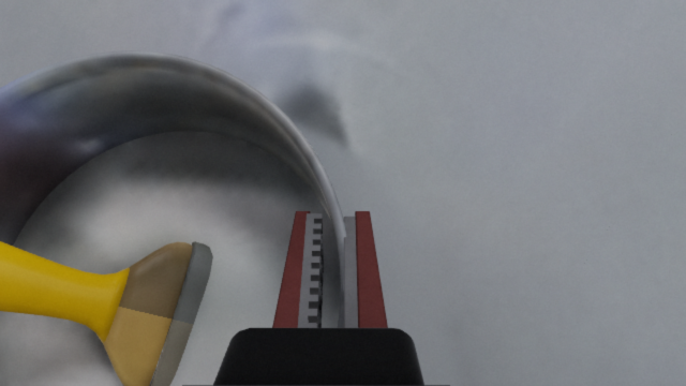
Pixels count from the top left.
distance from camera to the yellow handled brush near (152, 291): 18.5 centimetres.
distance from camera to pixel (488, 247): 24.5 centimetres.
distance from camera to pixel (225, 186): 20.3 centimetres.
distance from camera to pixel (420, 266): 24.7 centimetres.
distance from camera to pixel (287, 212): 19.7 centimetres.
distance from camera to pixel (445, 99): 26.6 centimetres.
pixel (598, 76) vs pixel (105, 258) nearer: Pixel (105, 258).
